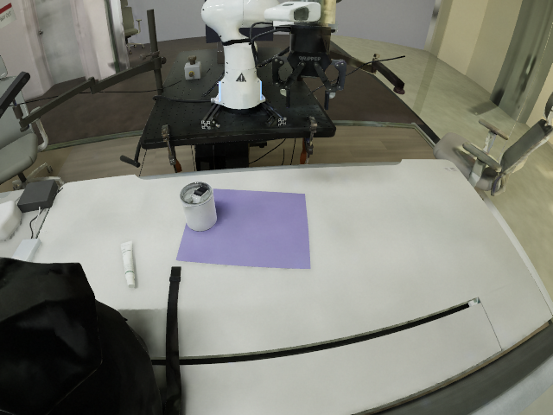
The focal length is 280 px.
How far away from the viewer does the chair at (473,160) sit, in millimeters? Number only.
1572
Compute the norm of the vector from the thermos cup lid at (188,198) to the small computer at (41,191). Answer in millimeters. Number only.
606
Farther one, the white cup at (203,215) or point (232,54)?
point (232,54)
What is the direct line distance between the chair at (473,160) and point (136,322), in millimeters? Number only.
2040
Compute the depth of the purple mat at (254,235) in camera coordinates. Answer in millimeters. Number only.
721
